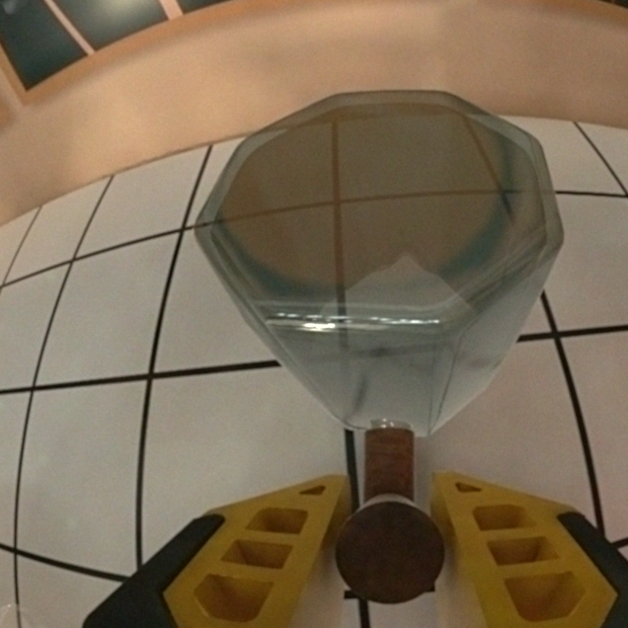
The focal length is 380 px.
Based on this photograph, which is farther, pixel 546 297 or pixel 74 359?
pixel 74 359

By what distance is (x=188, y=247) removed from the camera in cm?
22.7

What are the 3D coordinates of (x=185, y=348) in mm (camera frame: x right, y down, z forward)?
(-66, 16, 188)

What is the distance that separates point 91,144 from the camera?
11.15 inches

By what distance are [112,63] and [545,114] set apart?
1.143 ft

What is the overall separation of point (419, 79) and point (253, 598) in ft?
1.026

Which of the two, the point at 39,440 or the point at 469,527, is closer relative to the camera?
the point at 469,527

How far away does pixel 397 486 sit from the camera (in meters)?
0.105

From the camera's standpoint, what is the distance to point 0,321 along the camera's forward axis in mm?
244

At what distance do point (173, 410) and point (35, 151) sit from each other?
11.73 inches

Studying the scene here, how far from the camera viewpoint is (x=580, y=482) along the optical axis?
117 mm

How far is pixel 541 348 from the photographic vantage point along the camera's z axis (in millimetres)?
151

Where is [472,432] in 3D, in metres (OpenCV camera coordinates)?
(0.063, 0.047, 0.139)

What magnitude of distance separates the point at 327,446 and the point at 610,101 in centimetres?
35.7

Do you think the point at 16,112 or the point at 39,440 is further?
the point at 16,112

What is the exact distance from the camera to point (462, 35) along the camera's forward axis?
0.212 metres

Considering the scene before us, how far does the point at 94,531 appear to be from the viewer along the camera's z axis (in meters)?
0.146
